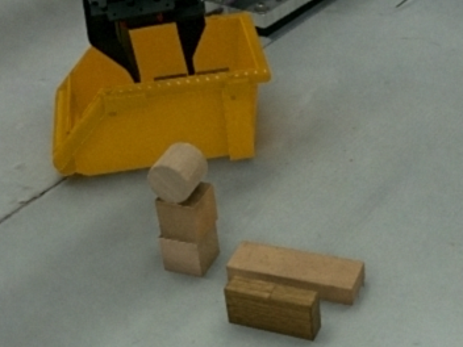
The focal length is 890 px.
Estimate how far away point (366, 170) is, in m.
0.724
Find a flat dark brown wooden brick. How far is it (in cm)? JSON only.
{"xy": [241, 299], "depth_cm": 56.5}
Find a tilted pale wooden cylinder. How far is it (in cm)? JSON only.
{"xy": [184, 172], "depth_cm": 57.5}
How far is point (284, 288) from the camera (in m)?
0.563
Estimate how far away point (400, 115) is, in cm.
79.3
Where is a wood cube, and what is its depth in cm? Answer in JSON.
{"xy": [172, 250], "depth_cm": 61.2}
